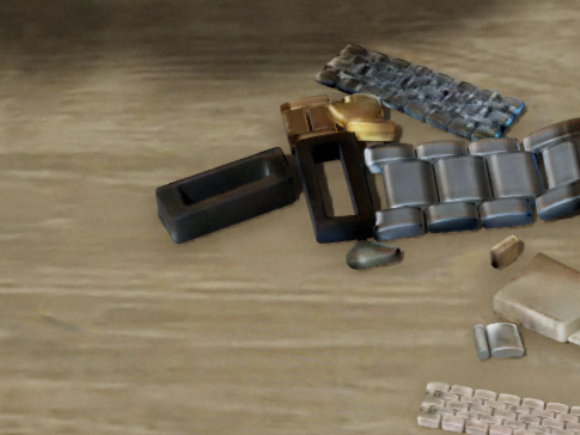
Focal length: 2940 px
Q: what depth is the black strap keeper seen at (196, 213) at
Use meters.
A: Around 0.542 m.
Q: For this image, determine the depth of the small grey teardrop fragment seen at (361, 257). Use meters.
A: Around 0.535 m.
Q: How far is pixel (98, 153) from where the picture was taken? Use meters.
A: Around 0.567 m.
Q: What's the camera's distance to pixel (263, 351)? Use meters.
A: Around 0.522 m.
Q: How far off is pixel (501, 208) from whoever took this picture? Use meters.
A: Around 0.542 m.
Q: Estimate the camera's range to pixel (470, 241). Use meters.
A: Around 0.542 m.
Q: Give me the range from the camera to pixel (243, 369). Use meters.
A: Around 0.519 m.
Q: Quick one: depth of pixel (96, 240)? Use meters.
A: Around 0.548 m.
